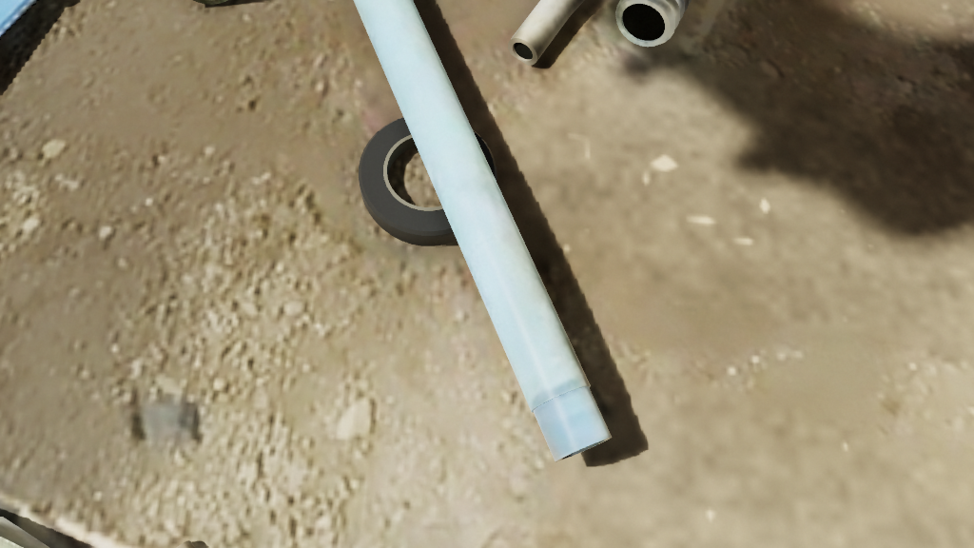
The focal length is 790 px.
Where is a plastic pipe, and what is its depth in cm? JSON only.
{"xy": [569, 400], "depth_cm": 34.1}
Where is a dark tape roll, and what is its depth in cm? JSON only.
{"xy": [386, 142], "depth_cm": 40.7}
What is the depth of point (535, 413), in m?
0.35
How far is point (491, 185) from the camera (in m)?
0.38
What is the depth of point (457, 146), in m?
0.38
